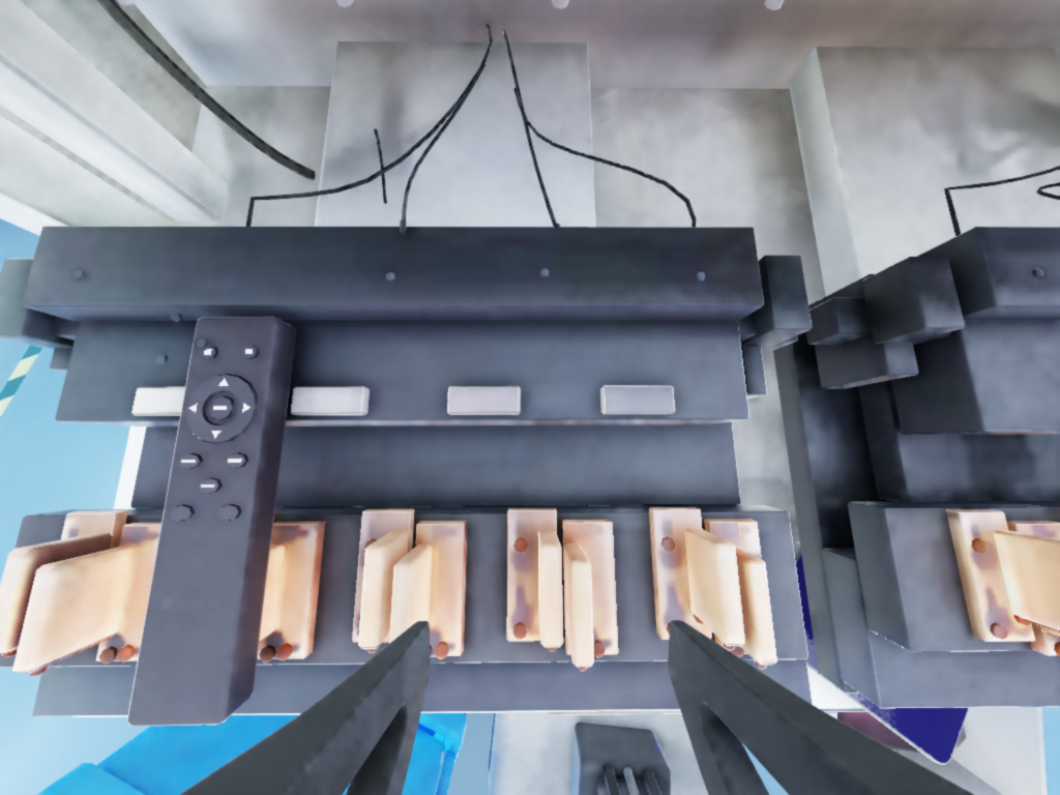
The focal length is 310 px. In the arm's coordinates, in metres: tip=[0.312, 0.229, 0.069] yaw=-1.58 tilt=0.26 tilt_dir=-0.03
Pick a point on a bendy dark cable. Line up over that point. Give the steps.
Bendy dark cable: at (209, 102)
Going straight down, the gripper lands at: (541, 573)
Gap right in the image: about -0.222 m
Gap up in the image: about 0.277 m
Image right, in the arm's axes = (cos(yaw), sin(yaw)) = (cos(-1.58), sin(-1.58)) = (-0.009, -1.000)
Image up, in the arm's axes = (-sin(yaw), cos(yaw)) = (1.000, -0.009)
Move = gap right * image right + gap up * image up = -0.222 * (-0.009, -1.000) + 0.277 * (1.000, -0.009) = (0.279, 0.220) m
Target = tip + move = (0.312, 0.229) + (0.279, 0.220) = (0.591, 0.449) m
Length of the move = sqrt(0.279^2 + 0.220^2) = 0.355 m
Lined up already (within 0.02 m)? 0.355 >= 0.02, so no
